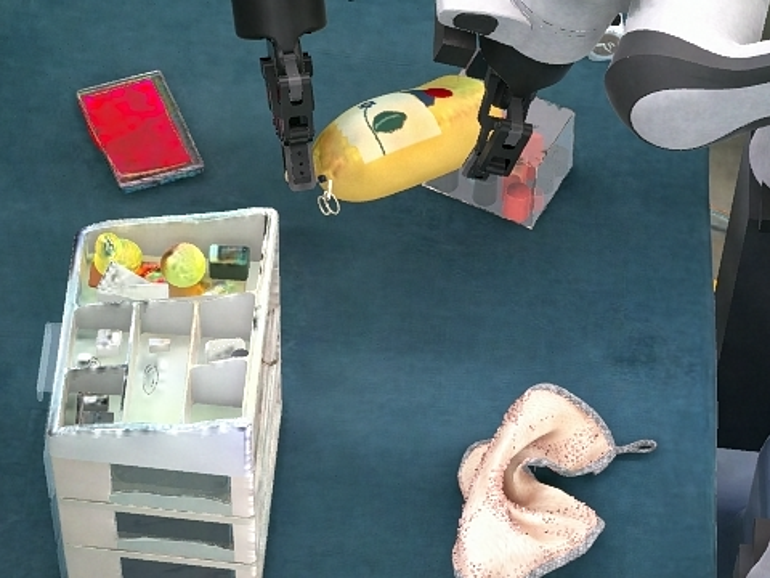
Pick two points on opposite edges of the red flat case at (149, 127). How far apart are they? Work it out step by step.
True size ≈ 8.3 cm
Edge pixels: (99, 150), (181, 113)
Size in pixels = √((181 − 99)² + (150 − 113)²) = 90 px
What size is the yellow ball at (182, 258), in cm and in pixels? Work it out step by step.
True size ≈ 3.4 cm
Edge pixels: (182, 242), (182, 287)
Size in pixels = 287 − 242 = 45 px
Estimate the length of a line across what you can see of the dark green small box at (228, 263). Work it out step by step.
True size ≈ 3.2 cm
Edge pixels: (208, 263), (249, 263)
Size in pixels = 249 − 208 = 41 px
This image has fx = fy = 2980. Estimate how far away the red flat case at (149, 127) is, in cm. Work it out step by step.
Depth = focal length × true size / size in pixels = 2980 × 8.3 / 90 = 274.8 cm
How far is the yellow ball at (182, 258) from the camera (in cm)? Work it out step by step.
Depth = focal length × true size / size in pixels = 2980 × 3.4 / 45 = 225.2 cm
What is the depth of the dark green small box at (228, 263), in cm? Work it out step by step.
Depth = focal length × true size / size in pixels = 2980 × 3.2 / 41 = 232.6 cm
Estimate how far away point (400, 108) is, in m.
2.420
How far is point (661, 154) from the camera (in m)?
2.709
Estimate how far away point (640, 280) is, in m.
2.608
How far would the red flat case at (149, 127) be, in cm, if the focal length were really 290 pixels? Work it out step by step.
Depth = focal length × true size / size in pixels = 290 × 8.3 / 90 = 26.7 cm
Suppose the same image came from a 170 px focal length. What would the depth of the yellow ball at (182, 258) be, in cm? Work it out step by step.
Depth = focal length × true size / size in pixels = 170 × 3.4 / 45 = 12.8 cm
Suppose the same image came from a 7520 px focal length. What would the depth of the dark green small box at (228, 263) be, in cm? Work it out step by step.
Depth = focal length × true size / size in pixels = 7520 × 3.2 / 41 = 586.9 cm
